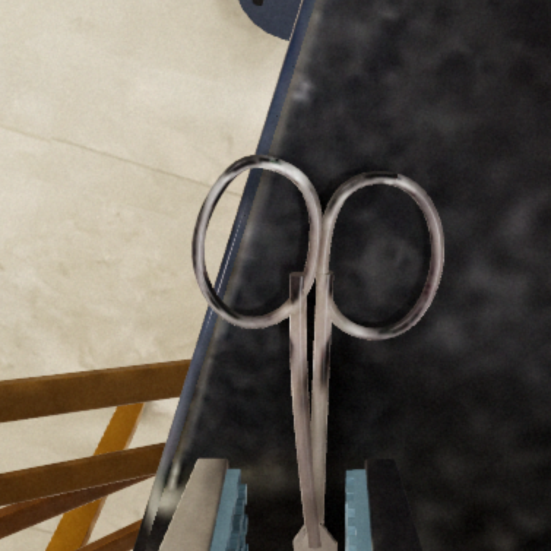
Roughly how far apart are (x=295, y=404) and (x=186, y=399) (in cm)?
2.0

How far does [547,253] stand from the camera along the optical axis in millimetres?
154

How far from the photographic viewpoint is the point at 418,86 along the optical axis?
0.482 ft

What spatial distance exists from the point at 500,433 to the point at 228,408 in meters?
0.049

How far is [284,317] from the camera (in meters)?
0.157

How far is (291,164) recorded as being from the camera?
152 millimetres

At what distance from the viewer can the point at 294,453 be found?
0.169 meters

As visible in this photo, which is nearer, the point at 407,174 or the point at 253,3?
the point at 407,174

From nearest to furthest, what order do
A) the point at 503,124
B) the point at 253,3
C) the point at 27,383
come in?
the point at 503,124
the point at 27,383
the point at 253,3

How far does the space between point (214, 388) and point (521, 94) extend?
2.88 inches

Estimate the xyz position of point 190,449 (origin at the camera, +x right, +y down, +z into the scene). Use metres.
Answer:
(-0.015, 0.031, 0.170)

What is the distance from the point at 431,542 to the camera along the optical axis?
0.173 meters

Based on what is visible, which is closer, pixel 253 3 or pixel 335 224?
pixel 335 224

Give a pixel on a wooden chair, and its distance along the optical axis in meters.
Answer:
(59, 487), 0.579 meters

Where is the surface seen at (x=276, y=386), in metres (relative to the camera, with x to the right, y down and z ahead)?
(0.000, 0.019, 0.165)

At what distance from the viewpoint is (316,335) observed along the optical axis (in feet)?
0.519

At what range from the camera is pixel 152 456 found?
61.9 centimetres

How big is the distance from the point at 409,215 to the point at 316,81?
0.027 metres
